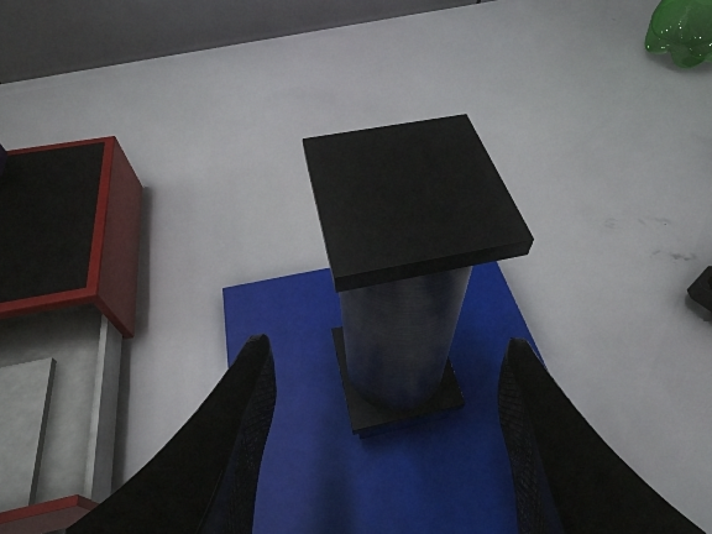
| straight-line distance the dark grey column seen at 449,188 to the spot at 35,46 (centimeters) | 39.7 |
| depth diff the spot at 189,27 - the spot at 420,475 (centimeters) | 19.7 |
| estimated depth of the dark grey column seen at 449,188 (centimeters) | 11.9 |
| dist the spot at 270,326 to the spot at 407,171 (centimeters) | 14.5 |
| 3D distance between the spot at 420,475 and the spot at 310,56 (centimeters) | 33.3 |
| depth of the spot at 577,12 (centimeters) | 43.5 |
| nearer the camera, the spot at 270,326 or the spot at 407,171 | spot at 407,171 |
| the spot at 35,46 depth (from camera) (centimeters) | 37.9 |
